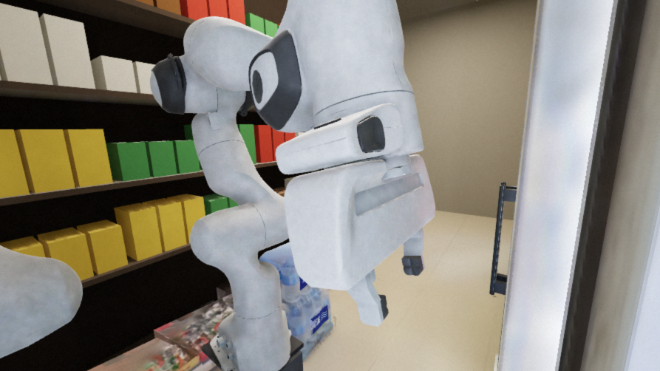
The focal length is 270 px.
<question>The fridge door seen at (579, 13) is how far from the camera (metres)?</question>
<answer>0.170</answer>
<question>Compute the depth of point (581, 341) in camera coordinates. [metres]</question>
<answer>0.205</answer>
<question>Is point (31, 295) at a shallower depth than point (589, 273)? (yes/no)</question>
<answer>no</answer>
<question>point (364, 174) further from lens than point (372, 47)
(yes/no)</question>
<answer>no</answer>
